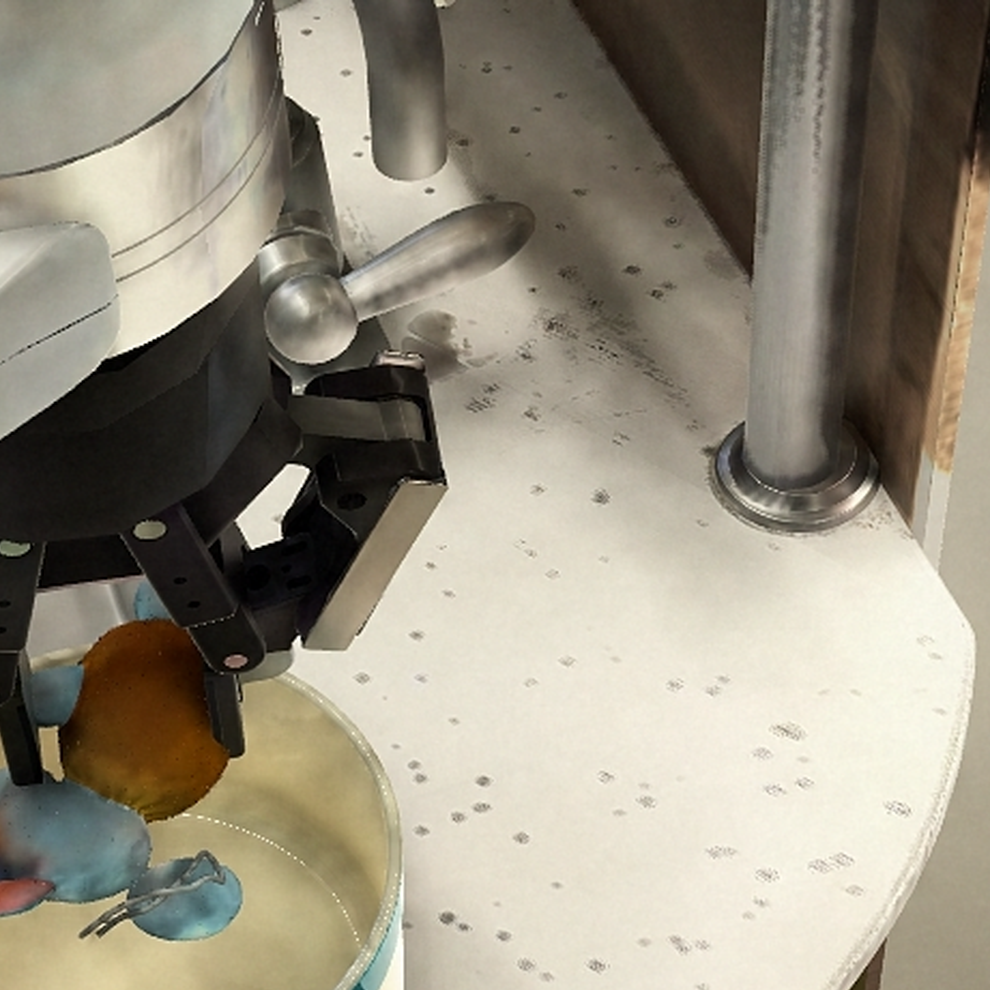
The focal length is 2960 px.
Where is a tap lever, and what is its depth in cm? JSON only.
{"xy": [434, 254], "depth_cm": 77.9}
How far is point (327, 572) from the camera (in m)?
0.58
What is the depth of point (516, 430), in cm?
81.2
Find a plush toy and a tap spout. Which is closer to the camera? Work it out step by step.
Plush toy: pixel (102, 703), depth ≈ 61.0 cm
Tap spout: pixel (398, 99), depth ≈ 68.6 cm
Compare the depths: 61.0 < 68.6
Closer to the camera: plush toy
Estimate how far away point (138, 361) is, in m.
0.47
